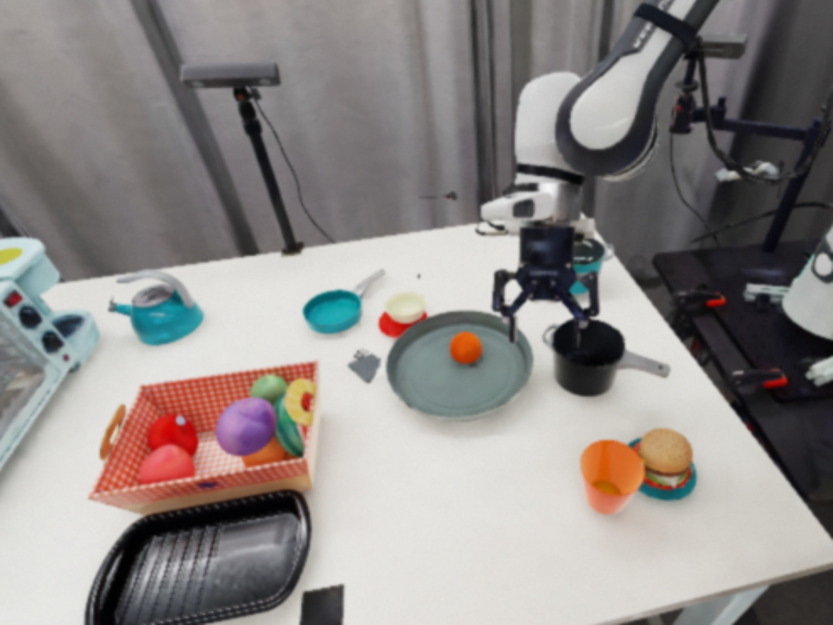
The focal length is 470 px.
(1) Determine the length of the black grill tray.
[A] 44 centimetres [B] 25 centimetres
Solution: B
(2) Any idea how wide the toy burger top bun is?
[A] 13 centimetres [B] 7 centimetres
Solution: B
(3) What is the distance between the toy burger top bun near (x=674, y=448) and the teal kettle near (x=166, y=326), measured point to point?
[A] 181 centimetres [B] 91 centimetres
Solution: B
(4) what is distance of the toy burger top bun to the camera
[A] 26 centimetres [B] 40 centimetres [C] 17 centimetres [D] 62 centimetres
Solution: D
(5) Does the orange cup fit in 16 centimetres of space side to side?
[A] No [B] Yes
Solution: B
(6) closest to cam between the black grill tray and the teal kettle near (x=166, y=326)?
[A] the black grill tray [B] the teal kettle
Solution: A
